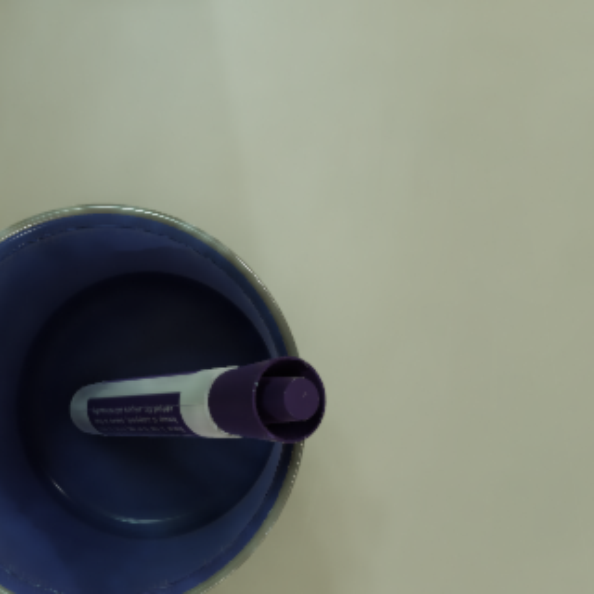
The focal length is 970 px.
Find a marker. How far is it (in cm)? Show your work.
Position in the image: (117, 411)
Opposite edges: (153, 374), (156, 436)
Apparent size = √((156 - 153)² + (436 - 374)²) = 62 px
True size ≈ 1.6 cm
Depth = focal length × true size / apparent size = 970 × 1.6 / 62 = 25.0 cm
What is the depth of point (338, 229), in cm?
31.4
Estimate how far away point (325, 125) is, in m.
0.317
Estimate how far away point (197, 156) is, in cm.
32.0
